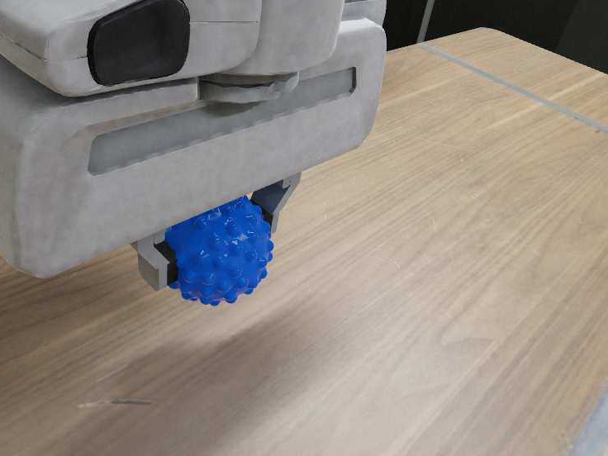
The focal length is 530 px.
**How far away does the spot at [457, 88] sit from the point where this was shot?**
about 28 inches

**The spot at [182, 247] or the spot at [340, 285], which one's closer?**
the spot at [182, 247]

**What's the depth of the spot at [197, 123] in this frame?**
about 8 inches

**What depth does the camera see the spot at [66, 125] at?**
about 6 inches

